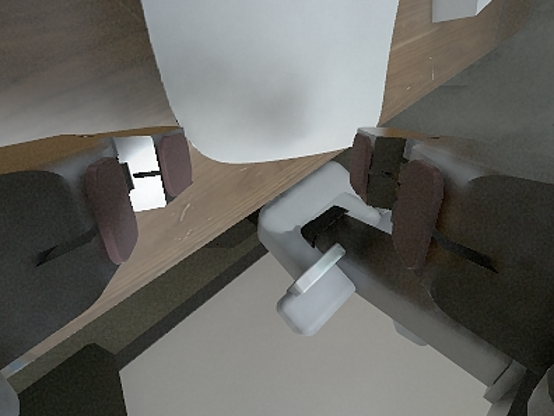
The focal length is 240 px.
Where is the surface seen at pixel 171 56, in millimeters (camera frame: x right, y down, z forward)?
(-57, -82, 136)

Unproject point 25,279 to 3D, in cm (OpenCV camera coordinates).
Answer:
(-5.0, 1.4, 5.0)

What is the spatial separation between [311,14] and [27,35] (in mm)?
191

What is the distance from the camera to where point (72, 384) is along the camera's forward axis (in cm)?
100.3

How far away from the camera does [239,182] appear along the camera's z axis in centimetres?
29.9

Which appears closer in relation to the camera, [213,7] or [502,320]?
[502,320]

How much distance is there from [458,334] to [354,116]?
1.245 ft

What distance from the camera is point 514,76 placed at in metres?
0.78

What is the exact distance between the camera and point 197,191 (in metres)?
0.27

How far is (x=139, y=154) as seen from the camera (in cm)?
10.8

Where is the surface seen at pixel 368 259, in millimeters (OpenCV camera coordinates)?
(195, 110, 504)

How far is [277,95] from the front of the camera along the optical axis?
0.19m

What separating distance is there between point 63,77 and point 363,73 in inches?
9.47

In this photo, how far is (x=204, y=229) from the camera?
0.958 feet

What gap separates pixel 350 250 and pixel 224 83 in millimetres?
459

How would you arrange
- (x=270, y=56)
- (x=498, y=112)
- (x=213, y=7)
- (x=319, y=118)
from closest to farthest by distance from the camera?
(x=213, y=7) < (x=270, y=56) < (x=319, y=118) < (x=498, y=112)

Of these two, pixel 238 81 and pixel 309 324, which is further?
pixel 309 324

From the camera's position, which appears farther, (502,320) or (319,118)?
(319,118)

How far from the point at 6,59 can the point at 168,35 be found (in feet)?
0.39

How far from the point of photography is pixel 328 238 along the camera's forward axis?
1.906 ft

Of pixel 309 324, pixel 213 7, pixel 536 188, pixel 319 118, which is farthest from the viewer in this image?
pixel 309 324

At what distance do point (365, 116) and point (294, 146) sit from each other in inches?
3.50

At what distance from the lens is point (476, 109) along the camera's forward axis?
2.949 ft
